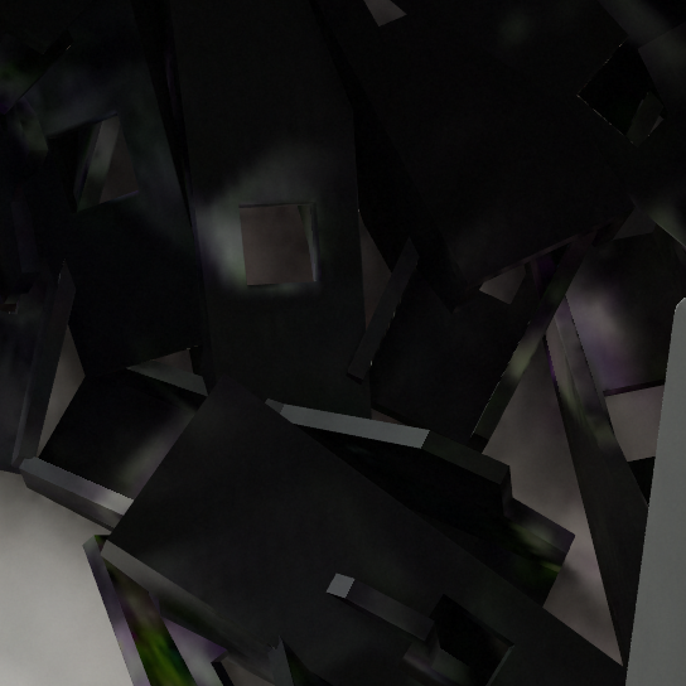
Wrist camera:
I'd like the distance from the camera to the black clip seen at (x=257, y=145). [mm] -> 161
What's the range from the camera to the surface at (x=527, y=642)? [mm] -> 147
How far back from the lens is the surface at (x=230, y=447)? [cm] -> 14.7
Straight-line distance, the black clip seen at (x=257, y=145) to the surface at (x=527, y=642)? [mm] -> 49
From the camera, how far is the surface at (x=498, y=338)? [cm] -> 16.8
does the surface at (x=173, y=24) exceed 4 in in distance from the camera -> Yes.
